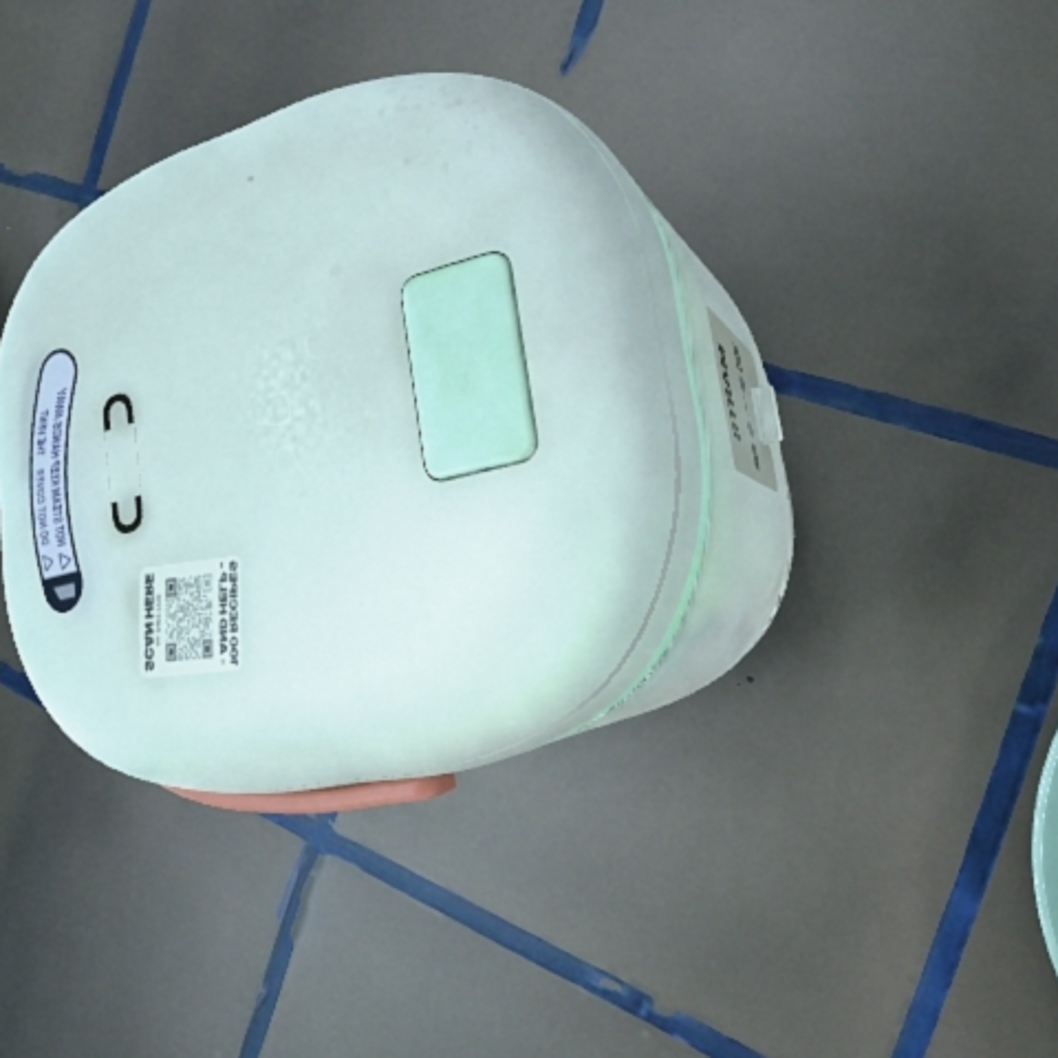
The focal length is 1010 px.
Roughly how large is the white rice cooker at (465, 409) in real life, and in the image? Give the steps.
Physical size ≈ 19.7 cm
Opposite edges: (5, 595), (733, 302)
Size in pixels = √((733 − 5)² + (595 − 302)²) = 785 px
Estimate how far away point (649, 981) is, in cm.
37.7
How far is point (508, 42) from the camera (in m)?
0.428
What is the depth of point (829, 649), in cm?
36.4
